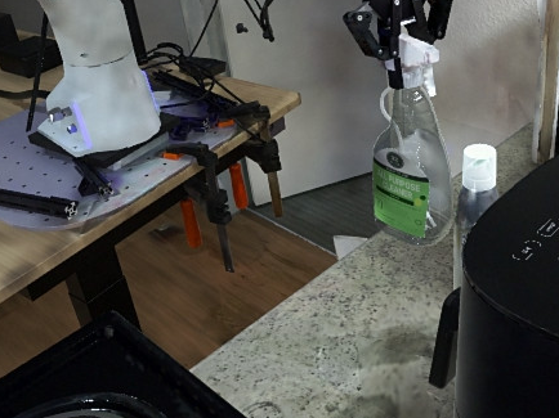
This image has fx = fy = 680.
further back: the clear spray bottle at (429, 207) or the surface at (548, 139): surface at (548, 139)
the surface at (403, 39) distance to camera (centimetres): 77
est. distance the surface at (501, 396) to the clear spray bottle at (429, 207) (centimetres): 43
